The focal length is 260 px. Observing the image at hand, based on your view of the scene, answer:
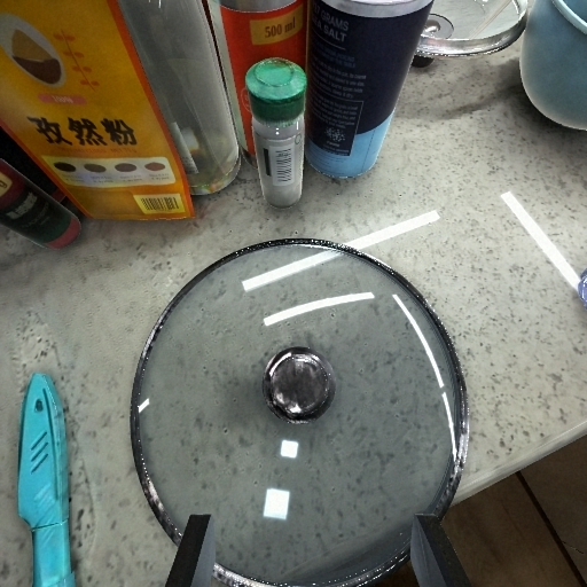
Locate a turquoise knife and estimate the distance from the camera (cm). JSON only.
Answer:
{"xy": [53, 550], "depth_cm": 17.4}

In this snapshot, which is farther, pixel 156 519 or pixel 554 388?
pixel 554 388

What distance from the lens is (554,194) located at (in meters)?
0.28

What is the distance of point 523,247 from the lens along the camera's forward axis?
0.845 ft

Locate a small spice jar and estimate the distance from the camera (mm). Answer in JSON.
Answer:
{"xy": [279, 156], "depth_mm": 205}

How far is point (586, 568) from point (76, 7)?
1442 mm

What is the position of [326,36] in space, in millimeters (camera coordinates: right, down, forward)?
(22, -176, 178)

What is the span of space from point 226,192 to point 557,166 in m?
0.37

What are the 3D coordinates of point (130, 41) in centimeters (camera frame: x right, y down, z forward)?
(-9.2, -14.2, 14.7)

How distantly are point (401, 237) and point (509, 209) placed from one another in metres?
0.12

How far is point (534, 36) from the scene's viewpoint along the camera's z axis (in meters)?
0.26

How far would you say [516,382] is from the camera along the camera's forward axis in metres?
0.22

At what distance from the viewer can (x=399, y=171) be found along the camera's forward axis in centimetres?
28.8

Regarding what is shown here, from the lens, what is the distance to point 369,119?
0.22 meters

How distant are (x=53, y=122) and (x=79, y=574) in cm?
31.0

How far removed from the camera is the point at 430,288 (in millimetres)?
244

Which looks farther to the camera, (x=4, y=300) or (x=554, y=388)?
(x=4, y=300)

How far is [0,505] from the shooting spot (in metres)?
0.19

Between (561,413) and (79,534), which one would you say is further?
(561,413)
